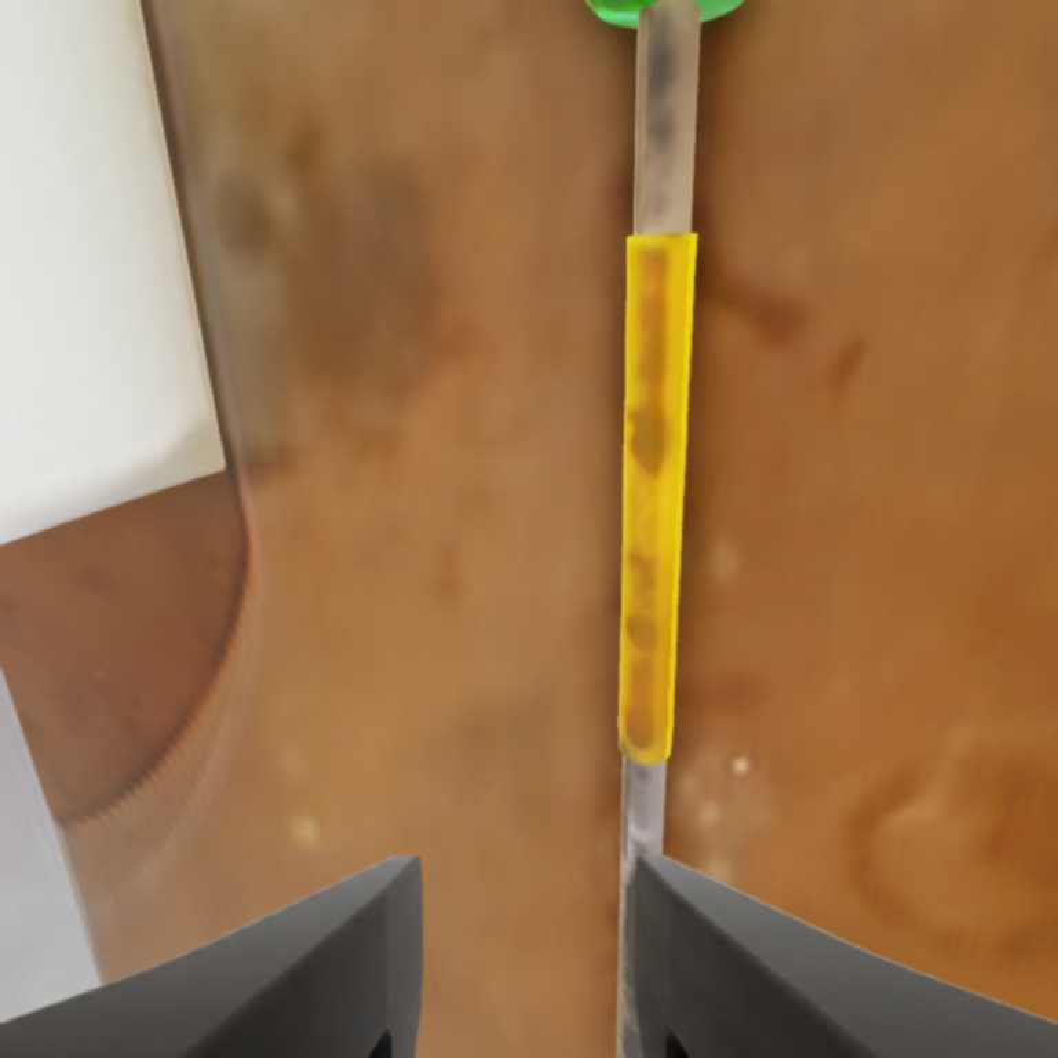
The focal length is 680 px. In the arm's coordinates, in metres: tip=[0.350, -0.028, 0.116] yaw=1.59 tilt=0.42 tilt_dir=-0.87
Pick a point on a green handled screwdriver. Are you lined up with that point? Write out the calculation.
Green handled screwdriver: pixel (659, 302)
Spot straight below the gripper: (632, 657)
Error right in the image ≈ 0.001 m
Error up in the image ≈ 0.056 m
Image right, in the arm's axes = (cos(yaw), sin(yaw)) = (cos(1.59), sin(1.59)) = (-0.019, 1.000)
Image up, in the arm's axes = (-sin(yaw), cos(yaw)) = (-1.000, -0.019)
Move = error right × image right + error up × image up = 0.001 × (-0.019, 1.000) + 0.056 × (-1.000, -0.019) = (-0.056, 0.000) m
New position = tip + move = (0.350, -0.028) + (-0.056, 0.000) = (0.294, -0.028) m
Distance to move = √((-0.056)² + 0.000²) = 0.056 m
Lined up (within 0.02 m)? 0.056 ≥ 0.02, so no
